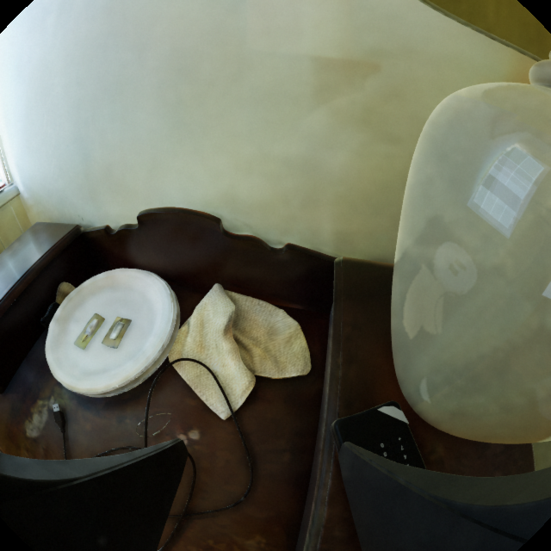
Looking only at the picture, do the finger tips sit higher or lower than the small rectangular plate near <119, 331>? lower
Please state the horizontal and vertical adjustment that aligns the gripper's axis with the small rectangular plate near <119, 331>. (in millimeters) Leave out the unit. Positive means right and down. (-241, 93)
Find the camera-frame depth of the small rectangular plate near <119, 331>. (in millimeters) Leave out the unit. 340
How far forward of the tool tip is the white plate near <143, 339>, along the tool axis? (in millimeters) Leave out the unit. 232
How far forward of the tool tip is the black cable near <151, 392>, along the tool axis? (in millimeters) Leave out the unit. 120
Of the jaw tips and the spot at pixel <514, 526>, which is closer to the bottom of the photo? the spot at pixel <514, 526>
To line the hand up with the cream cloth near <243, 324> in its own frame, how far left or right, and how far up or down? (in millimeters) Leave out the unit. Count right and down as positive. (-42, 85)
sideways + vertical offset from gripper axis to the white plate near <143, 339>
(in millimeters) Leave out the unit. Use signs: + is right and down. (-195, 101)
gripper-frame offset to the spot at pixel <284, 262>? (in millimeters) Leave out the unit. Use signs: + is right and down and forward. (19, -2, 292)
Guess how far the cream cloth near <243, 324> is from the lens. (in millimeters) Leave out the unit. 366
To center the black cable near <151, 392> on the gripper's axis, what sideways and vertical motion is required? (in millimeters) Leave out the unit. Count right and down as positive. (-129, 95)
